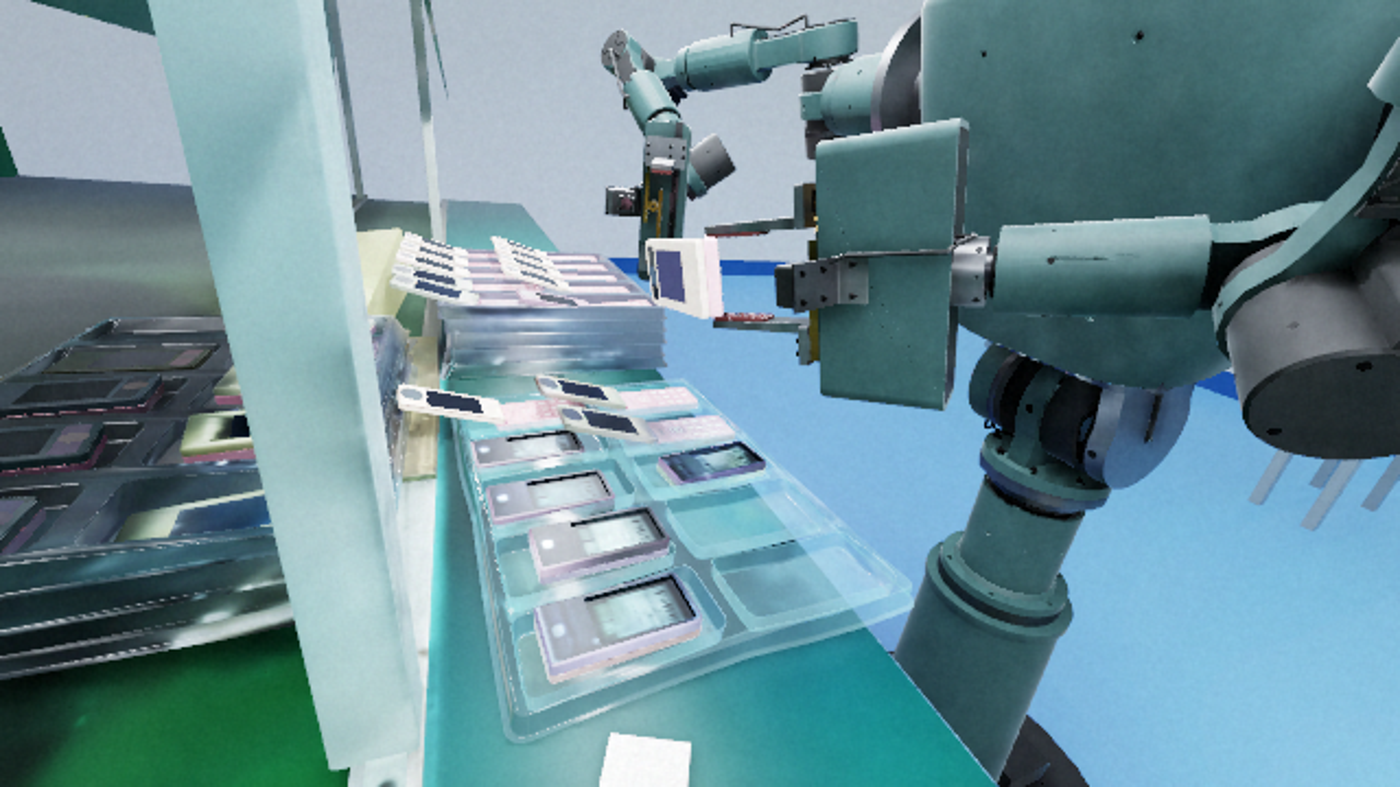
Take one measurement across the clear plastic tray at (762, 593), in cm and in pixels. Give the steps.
Real span ≈ 30.6 cm
Edges: (481, 581), (828, 507)
Span in pixels = √((828 − 481)² + (581 − 507)²) = 355 px
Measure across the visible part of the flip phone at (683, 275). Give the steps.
Real span ≈ 5.3 cm
Edges: (681, 238), (687, 314)
Span in pixels = √((687 − 681)² + (314 − 238)²) = 76 px
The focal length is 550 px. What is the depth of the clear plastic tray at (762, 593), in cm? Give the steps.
Distance = focal length × real span / span in pixels = 550 × 30.6 / 355 = 47.4 cm
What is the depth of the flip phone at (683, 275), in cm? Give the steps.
Distance = focal length × real span / span in pixels = 550 × 5.3 / 76 = 38.4 cm
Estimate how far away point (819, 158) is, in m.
0.31
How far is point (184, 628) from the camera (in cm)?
34.1
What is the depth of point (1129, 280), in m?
0.25
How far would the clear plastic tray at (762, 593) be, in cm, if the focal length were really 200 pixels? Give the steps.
Distance = focal length × real span / span in pixels = 200 × 30.6 / 355 = 17.2 cm
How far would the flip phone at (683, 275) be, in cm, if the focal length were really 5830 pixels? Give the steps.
Distance = focal length × real span / span in pixels = 5830 × 5.3 / 76 = 406.6 cm
